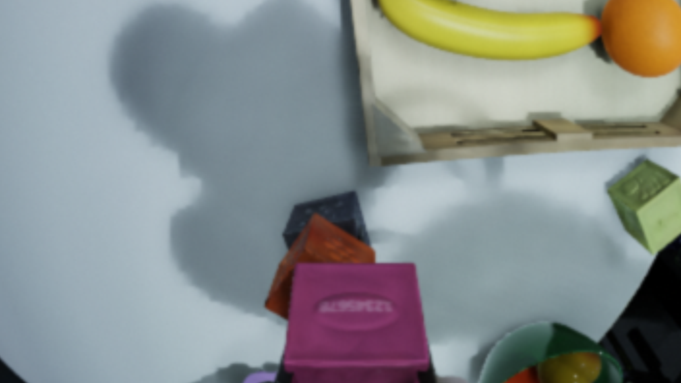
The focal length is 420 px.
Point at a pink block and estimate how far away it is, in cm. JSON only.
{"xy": [358, 378], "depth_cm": 15.4}
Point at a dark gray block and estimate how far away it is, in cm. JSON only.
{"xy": [341, 211], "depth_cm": 31.6}
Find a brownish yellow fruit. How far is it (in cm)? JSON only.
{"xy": [560, 374], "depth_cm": 32.2}
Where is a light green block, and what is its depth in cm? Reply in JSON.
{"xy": [643, 215], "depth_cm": 29.8}
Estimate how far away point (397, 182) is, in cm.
34.2
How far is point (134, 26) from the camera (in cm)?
28.3
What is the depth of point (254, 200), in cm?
34.8
